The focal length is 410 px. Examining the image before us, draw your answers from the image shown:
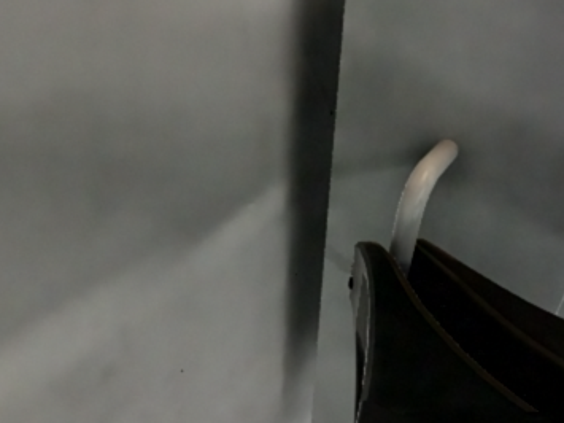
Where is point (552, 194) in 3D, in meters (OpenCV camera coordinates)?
(0.071, -0.005, 0.115)

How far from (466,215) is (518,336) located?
5.7 centimetres

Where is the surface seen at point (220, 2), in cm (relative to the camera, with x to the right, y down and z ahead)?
(-1.7, -5.8, 10.7)

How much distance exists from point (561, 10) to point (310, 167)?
0.369 feet

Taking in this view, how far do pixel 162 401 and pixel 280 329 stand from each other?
3.29 inches

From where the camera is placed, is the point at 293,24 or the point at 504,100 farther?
the point at 293,24

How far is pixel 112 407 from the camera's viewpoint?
12.7 centimetres

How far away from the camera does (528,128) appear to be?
109 mm

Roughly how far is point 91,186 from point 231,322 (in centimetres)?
9.7

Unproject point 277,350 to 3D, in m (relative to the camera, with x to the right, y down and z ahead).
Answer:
(-0.004, 0.071, 0.228)

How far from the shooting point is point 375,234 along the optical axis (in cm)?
15.3

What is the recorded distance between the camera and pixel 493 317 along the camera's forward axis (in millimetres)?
87

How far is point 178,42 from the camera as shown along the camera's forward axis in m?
0.099

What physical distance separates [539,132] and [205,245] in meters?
0.102

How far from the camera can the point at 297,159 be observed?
0.581 ft

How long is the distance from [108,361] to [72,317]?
0.077 ft

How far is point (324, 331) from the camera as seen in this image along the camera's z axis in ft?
0.638

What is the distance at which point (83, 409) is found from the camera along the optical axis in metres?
0.117

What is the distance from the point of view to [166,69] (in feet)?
0.325
